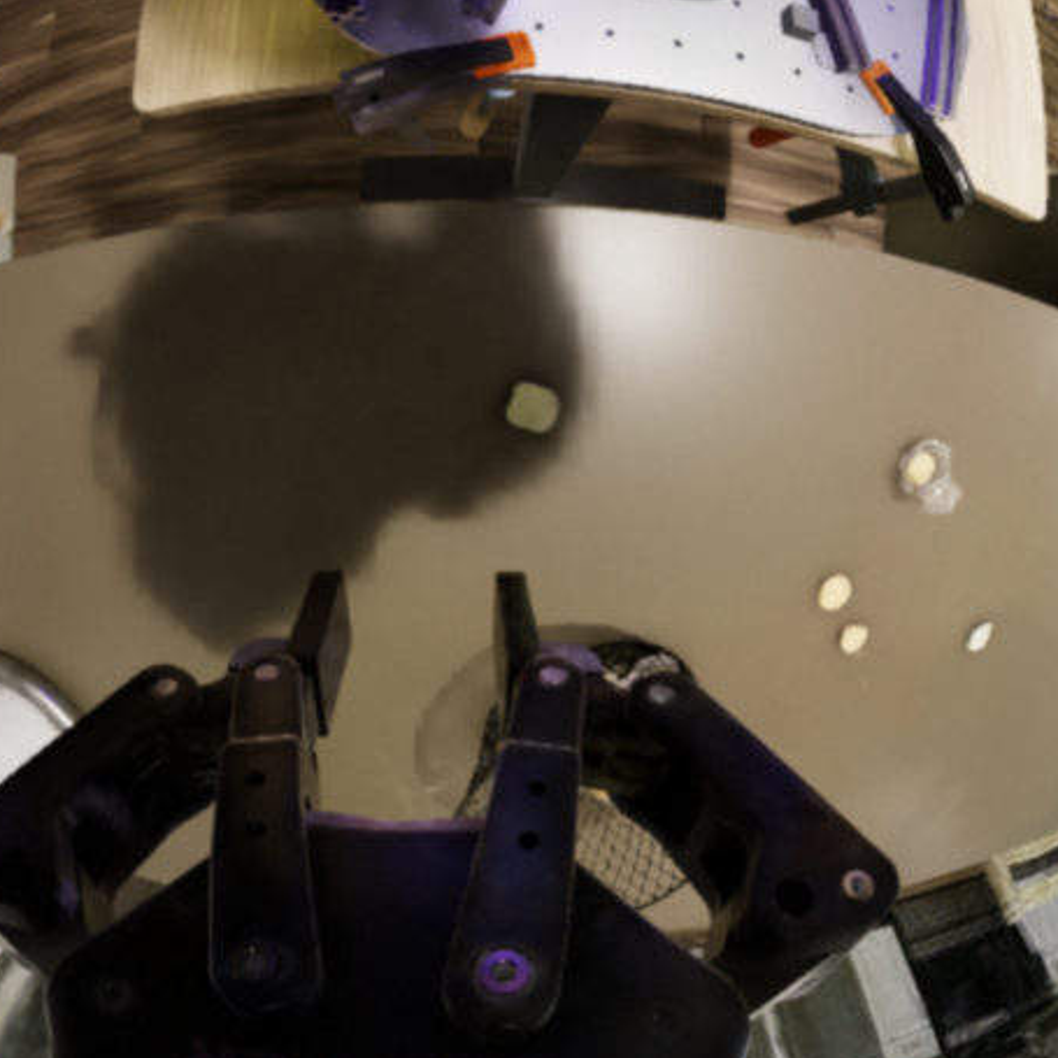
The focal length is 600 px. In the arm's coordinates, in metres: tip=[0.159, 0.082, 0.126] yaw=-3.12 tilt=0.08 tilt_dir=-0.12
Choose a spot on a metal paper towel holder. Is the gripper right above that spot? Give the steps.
Metal paper towel holder: pixel (52, 708)
Spot straight below the gripper: (463, 427)
Offset right in the picture: about -0.339 m
Offset up in the picture: about -0.226 m
Picture right, in the arm's axes = (cos(yaw), sin(yaw)) = (cos(-3.12), sin(-3.12)) = (-1.000, -0.022)
Picture up, in the arm's axes = (-sin(yaw), cos(yaw)) = (0.022, -1.000)
Move = offset right * picture right + offset up * picture up = -0.339 * (-1.000, -0.022) + (-0.226) * (0.022, -1.000) = (0.334, 0.233) m
New position = tip + move = (0.159, 0.082) + (0.334, 0.233) = (0.493, 0.315) m
Length of the move = sqrt(0.334^2 + 0.233^2) = 0.407 m
Lined up (within 0.02 m)? 0.407 >= 0.02, so no
